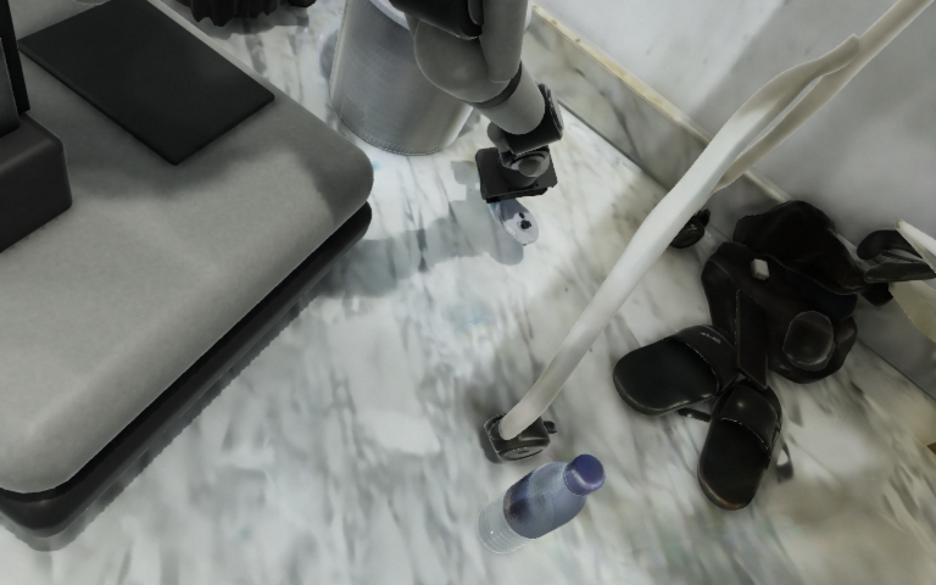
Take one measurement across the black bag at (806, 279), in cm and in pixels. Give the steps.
Actual span ≈ 26.7 cm
Edges: (746, 215), (857, 333)
Apparent span = √((857 − 746)² + (333 − 215)²) = 162 px
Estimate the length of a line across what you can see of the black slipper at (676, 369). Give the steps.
Actual span ≈ 10.9 cm
Edges: (664, 338), (691, 405)
Apparent span = √((691 − 664)² + (405 − 338)²) = 72 px
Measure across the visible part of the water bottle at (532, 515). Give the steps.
Actual span ≈ 5.8 cm
Edges: (513, 484), (544, 535)
Apparent span = √((544 − 513)² + (535 − 484)²) = 60 px
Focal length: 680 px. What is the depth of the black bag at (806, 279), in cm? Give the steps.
Distance = focal length × actual span / apparent span = 680 × 26.7 / 162 = 112.1 cm
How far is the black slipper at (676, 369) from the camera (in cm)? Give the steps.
Distance = focal length × actual span / apparent span = 680 × 10.9 / 72 = 102.9 cm
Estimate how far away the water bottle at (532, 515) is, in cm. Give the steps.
Distance = focal length × actual span / apparent span = 680 × 5.8 / 60 = 65.7 cm
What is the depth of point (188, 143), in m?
0.664
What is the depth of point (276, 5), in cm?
104.2
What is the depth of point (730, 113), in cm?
112.9
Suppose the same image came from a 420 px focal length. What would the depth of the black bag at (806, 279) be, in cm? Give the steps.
Distance = focal length × actual span / apparent span = 420 × 26.7 / 162 = 69.2 cm
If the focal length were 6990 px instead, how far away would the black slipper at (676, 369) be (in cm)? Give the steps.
Distance = focal length × actual span / apparent span = 6990 × 10.9 / 72 = 1058.2 cm
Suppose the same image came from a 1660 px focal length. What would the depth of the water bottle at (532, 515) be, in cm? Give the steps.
Distance = focal length × actual span / apparent span = 1660 × 5.8 / 60 = 160.5 cm
